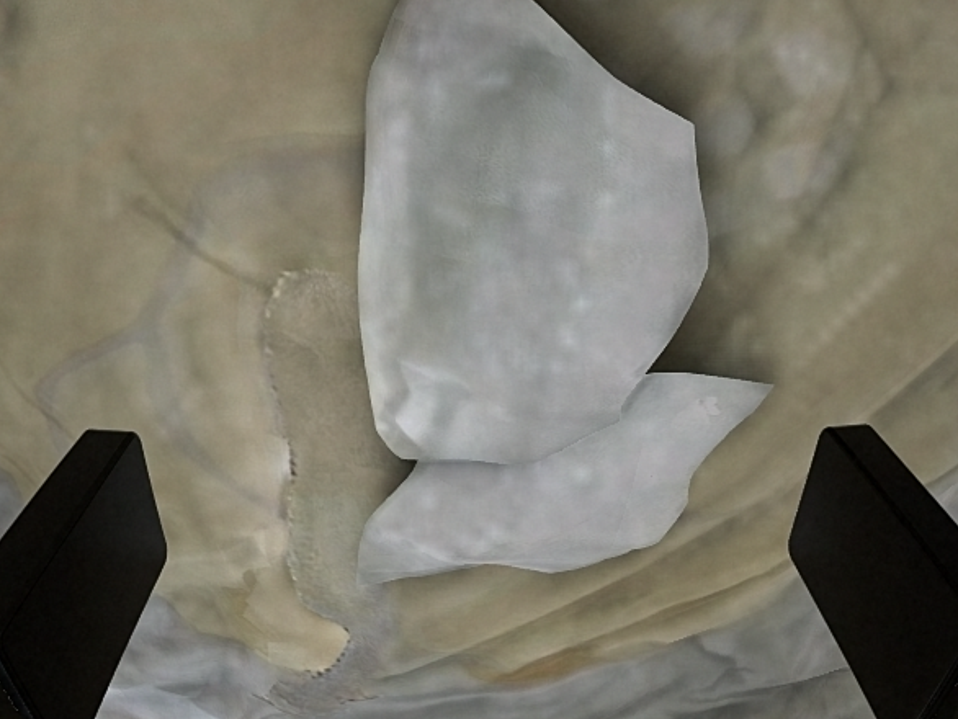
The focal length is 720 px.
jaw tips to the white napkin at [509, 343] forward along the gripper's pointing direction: 5.8cm
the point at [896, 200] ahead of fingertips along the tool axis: 8.8cm
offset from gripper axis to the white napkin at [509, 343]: Right: 0.9cm / down: 1.3cm
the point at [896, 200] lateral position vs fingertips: Right: 12.2cm
